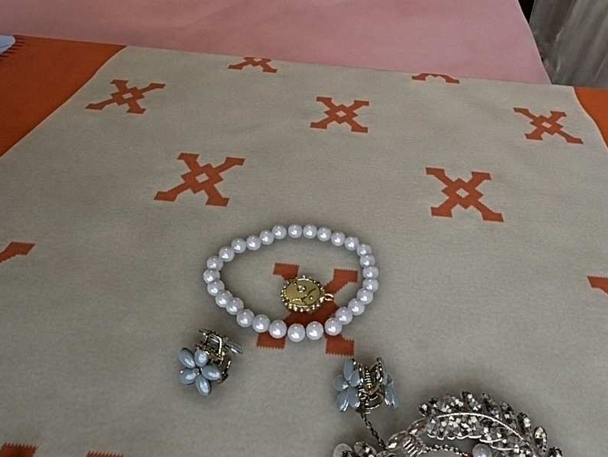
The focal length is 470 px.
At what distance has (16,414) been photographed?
0.16 metres

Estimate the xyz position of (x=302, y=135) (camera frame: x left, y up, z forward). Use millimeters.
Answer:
(1, 62, 313)

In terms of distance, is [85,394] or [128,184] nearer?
[85,394]

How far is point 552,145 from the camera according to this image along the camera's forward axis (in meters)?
0.32

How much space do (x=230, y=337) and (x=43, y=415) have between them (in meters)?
0.07

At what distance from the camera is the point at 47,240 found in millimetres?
230

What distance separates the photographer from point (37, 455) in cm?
15.4

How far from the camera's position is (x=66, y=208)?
249 millimetres

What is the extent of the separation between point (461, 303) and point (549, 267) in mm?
56

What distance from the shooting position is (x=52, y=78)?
361mm

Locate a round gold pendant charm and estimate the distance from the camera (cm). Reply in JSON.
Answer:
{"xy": [294, 290], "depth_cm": 20.4}

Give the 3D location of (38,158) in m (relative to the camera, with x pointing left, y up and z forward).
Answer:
(0.154, 0.041, 0.282)

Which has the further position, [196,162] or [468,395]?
[196,162]

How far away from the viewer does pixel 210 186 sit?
0.27 m

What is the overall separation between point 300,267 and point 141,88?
0.705 ft

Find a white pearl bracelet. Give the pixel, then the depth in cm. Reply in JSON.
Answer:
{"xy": [218, 289], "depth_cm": 20.2}

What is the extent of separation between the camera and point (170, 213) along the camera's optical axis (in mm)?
248

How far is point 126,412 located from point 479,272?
0.538 feet

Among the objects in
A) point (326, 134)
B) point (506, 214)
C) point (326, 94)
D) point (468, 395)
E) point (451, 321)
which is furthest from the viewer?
point (326, 94)
